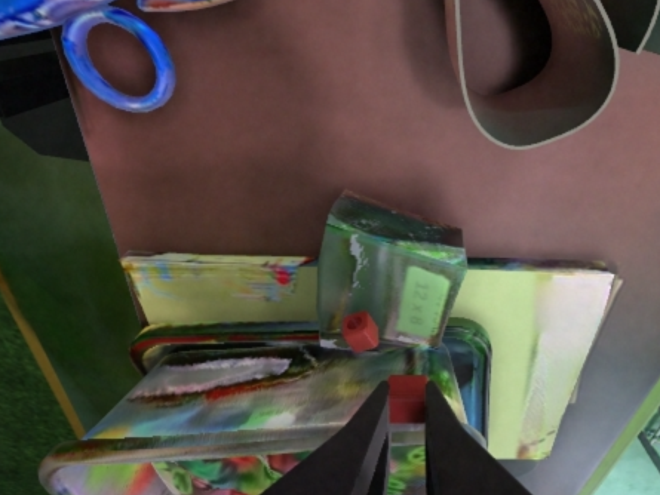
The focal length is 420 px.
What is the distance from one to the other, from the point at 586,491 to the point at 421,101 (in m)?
0.30

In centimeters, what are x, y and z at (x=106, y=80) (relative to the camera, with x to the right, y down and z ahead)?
(-7.7, -6.0, 17.4)

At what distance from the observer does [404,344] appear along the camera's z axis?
0.18 metres

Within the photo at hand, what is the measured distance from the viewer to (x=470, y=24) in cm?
13.4

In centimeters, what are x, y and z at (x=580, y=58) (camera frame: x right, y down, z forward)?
(7.0, -5.3, 10.5)

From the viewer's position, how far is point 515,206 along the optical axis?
165 mm

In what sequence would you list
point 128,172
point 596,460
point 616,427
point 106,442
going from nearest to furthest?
point 106,442 < point 128,172 < point 616,427 < point 596,460

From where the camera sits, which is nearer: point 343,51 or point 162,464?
point 343,51

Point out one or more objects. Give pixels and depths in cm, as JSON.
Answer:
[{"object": "red block", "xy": [356, 323], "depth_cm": 16.9}, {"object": "transparent greenish container", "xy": [405, 273], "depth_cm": 15.7}]

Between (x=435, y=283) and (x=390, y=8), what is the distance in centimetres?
9.7

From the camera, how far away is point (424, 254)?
15.2cm

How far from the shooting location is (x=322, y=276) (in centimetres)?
16.2

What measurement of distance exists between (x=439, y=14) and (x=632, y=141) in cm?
8.8

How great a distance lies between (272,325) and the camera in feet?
0.68

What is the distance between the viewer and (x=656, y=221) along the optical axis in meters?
0.15

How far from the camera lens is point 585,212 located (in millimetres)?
159

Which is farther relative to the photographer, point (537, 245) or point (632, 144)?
point (537, 245)

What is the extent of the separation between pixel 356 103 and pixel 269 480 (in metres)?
0.17
